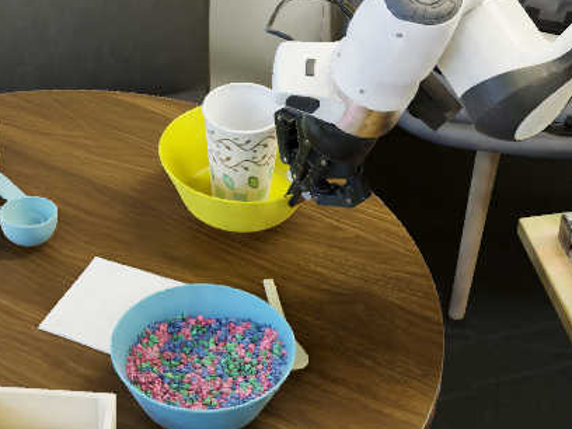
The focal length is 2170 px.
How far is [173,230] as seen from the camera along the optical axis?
228.2cm

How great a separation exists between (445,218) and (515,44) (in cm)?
199.3

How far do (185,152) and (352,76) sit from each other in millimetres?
348

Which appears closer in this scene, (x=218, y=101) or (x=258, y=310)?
(x=258, y=310)

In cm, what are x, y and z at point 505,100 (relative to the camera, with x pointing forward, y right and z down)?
(197.2, 19.8, -10.3)

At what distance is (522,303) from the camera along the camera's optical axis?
379.9cm

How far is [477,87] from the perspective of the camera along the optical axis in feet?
6.523

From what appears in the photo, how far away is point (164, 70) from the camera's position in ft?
11.667

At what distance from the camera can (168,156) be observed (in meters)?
2.268

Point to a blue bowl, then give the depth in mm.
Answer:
[222, 299], 2116 mm

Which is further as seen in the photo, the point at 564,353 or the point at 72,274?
the point at 564,353

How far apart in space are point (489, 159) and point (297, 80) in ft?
4.994

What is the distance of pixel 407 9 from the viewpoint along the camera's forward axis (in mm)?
1929

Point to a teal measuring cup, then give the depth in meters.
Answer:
[37, 225], 2.218 meters

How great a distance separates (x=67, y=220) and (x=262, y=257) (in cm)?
21.2

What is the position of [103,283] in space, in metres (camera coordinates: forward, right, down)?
(2.206, -0.186, 0.071)

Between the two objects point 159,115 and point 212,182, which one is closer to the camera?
point 212,182

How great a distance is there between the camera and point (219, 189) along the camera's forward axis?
2.263m

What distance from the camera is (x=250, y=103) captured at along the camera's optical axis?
2268 millimetres
